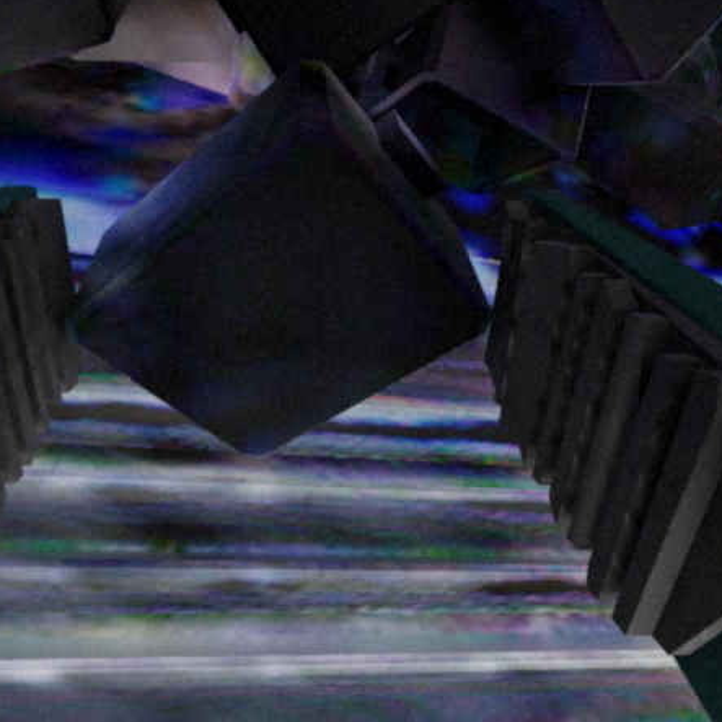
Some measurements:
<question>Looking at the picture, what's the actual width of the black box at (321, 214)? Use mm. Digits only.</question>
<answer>45</answer>
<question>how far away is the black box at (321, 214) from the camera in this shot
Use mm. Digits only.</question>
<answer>60</answer>
